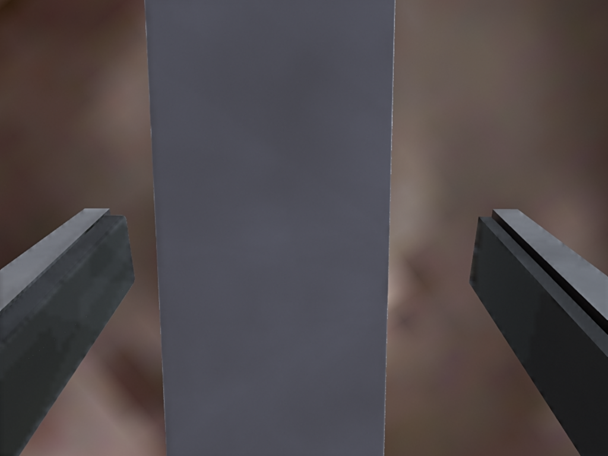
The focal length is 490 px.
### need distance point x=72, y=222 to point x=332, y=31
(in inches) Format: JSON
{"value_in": 1.9}

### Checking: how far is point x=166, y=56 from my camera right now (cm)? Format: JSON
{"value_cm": 7.5}

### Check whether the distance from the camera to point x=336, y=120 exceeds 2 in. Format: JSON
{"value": true}

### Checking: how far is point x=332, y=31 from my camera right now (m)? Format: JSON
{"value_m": 0.074}

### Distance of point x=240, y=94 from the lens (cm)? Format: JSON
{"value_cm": 7.6}

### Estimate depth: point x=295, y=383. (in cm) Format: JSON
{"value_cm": 8.3}

